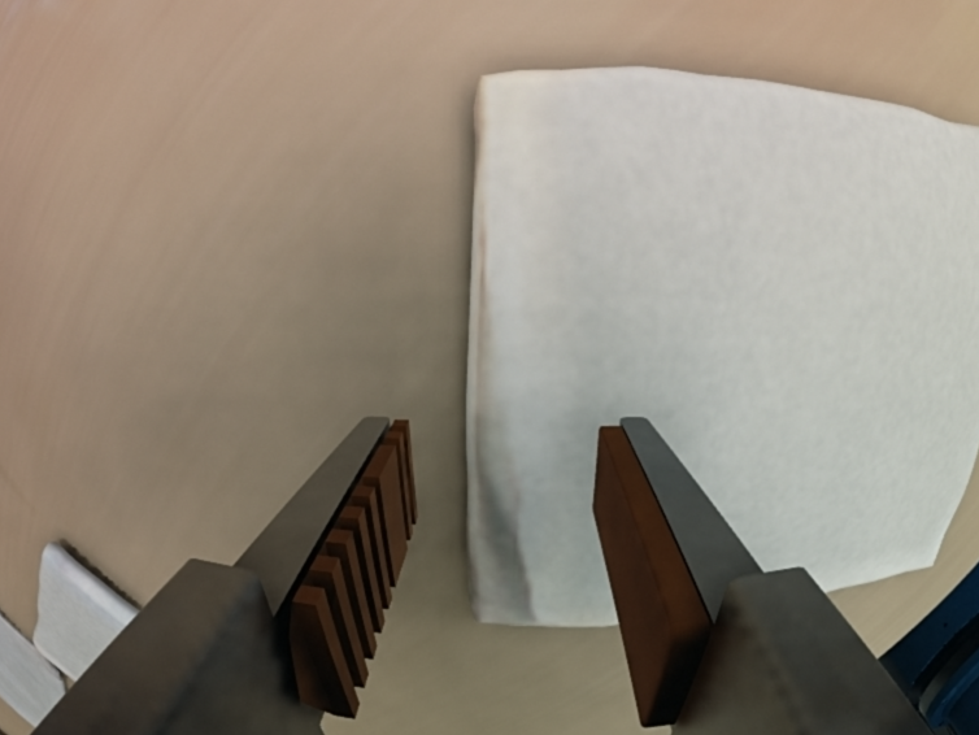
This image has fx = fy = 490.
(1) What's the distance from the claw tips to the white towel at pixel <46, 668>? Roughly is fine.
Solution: 39 cm.
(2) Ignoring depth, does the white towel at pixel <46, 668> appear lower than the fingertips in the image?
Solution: Yes.
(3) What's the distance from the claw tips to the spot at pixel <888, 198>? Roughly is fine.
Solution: 11 cm.
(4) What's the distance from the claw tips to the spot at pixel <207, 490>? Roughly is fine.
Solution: 11 cm.
